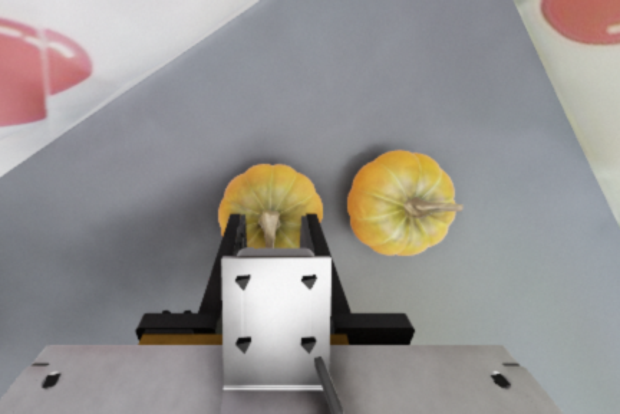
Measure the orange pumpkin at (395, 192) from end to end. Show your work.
Real size ≈ 7.6 cm
Edges: (377, 156), (423, 249)
Size in the image = √((423 - 377)² + (249 - 156)²) = 104 px
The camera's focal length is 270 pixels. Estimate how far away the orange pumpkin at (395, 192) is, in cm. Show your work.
Distance = focal length · real size / size in the image = 270 · 7.6 / 104 = 19.7 cm
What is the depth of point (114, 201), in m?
0.242
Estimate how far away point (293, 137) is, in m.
0.235
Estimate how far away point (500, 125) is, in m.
0.234
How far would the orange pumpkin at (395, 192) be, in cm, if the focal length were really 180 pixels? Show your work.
Distance = focal length · real size / size in the image = 180 · 7.6 / 104 = 13.2 cm
